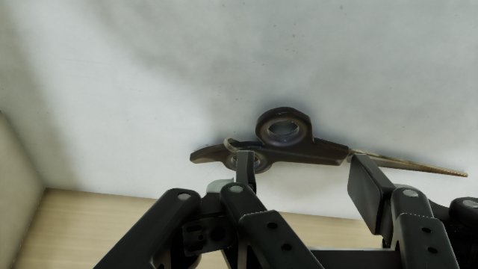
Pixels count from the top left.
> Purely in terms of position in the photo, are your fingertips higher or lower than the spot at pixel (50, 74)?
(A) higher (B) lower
(B)
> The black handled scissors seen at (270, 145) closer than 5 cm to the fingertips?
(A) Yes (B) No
(A)
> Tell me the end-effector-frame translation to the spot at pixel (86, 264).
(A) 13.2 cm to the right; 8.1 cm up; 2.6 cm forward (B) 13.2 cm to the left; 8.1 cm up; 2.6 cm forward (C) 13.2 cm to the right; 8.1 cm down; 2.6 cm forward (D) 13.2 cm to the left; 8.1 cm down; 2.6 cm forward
(D)
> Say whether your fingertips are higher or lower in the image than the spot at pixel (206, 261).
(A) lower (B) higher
(B)
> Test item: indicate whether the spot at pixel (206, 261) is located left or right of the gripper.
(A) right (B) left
(B)
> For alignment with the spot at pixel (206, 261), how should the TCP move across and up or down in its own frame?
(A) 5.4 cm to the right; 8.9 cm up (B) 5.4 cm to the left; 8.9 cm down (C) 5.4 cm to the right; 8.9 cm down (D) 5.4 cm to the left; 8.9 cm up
(B)
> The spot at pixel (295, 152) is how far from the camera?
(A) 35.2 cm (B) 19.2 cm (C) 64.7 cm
(B)
